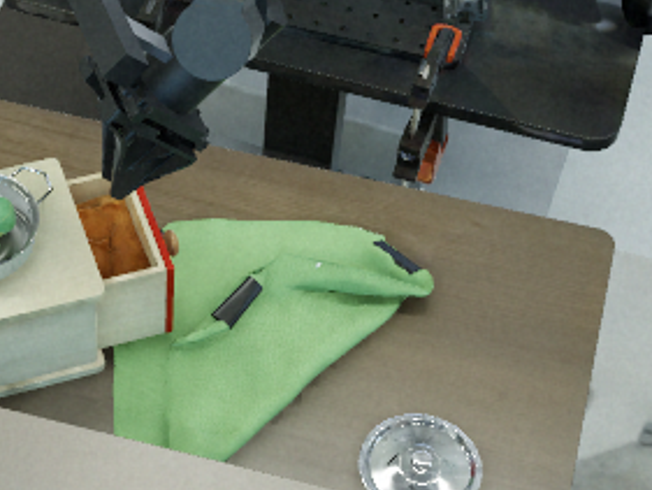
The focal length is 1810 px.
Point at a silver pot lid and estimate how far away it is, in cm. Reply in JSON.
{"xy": [451, 467], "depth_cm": 145.3}
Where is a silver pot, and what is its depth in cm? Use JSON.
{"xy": [10, 256], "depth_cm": 144.3}
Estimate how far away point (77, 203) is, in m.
1.524
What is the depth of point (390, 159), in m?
2.280
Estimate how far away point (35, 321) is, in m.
1.436
